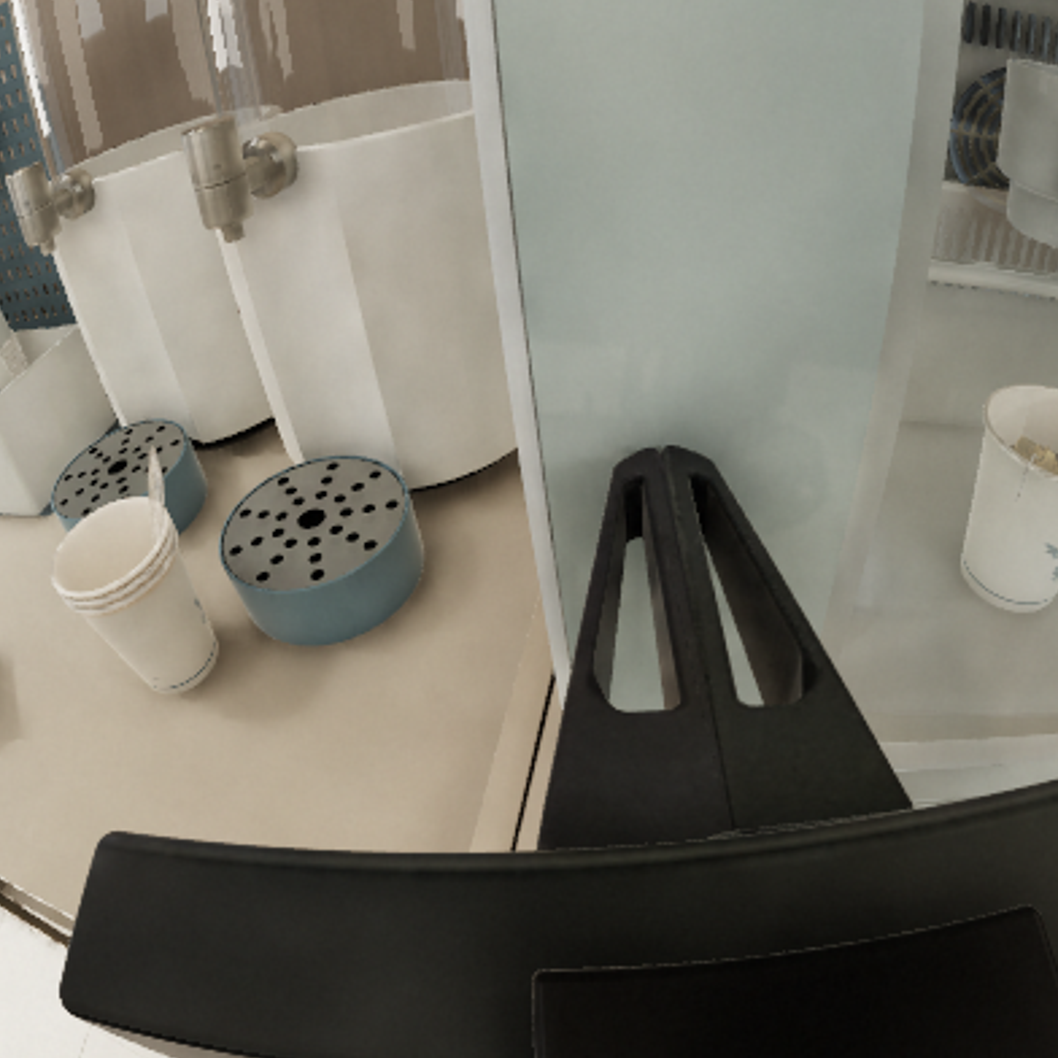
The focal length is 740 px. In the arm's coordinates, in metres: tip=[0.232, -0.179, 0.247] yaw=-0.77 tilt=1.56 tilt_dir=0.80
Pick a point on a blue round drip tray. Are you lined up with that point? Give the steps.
Blue round drip tray: at (354, 516)
Where the gripper would land if lowered straight down: (654, 916)
Offset right in the image ≈ -0.148 m
Offset up in the image ≈ 0.209 m
Image right, in the arm's axes = (cos(yaw), sin(yaw)) = (cos(-0.77), sin(-0.77)) = (0.718, -0.696)
Image up, in the arm's axes = (-sin(yaw), cos(yaw)) = (0.696, 0.718)
Move = offset right × image right + offset up × image up = -0.148 × (0.718, -0.696) + 0.209 × (0.696, 0.718) = (0.039, 0.253) m
Goal = tip + move = (0.232, -0.179) + (0.039, 0.253) = (0.271, 0.074) m
Distance to move = √(0.039² + 0.253²) = 0.256 m
Lined up (within 0.02 m)? 0.256 ≥ 0.02, so no
